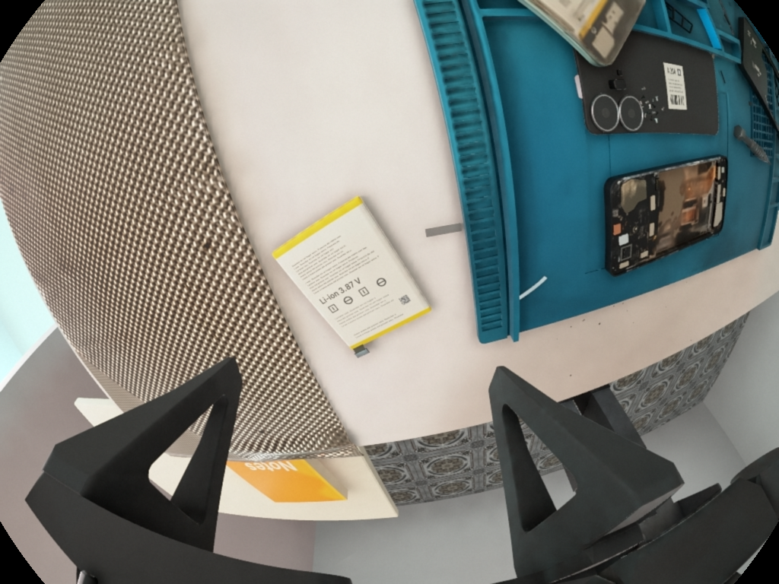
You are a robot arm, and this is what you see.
Measured at the fingertips, my distance to the open phone chassis is 22.5 centimeters.
Pixel <528, 126> is positioned to the gripper's right.
For the fingers to line up with pixel <158, 247>, the hand should shift 14.9 centimeters left.
From the hand camera's perspective, the white battery is offset from the gripper centerline by 0.4 centimeters up.
The arm's lateral step to align the jaws with pixel <552, 125> is 10.7 centimeters right.
